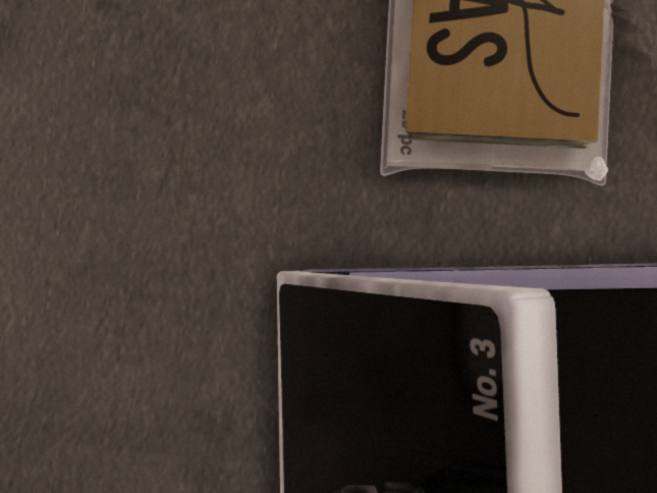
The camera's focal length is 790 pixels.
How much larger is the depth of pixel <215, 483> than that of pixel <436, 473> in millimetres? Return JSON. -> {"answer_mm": 95}
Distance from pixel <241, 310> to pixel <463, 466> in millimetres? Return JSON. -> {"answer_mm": 120}
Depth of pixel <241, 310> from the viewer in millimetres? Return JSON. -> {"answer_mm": 250}
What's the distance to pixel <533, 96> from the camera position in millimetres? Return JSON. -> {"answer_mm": 206}
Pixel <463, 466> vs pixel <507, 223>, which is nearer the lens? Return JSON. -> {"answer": "pixel <463, 466>"}
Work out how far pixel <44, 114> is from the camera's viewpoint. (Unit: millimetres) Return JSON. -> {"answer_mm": 258}
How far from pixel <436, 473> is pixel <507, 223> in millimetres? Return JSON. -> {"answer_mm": 103}
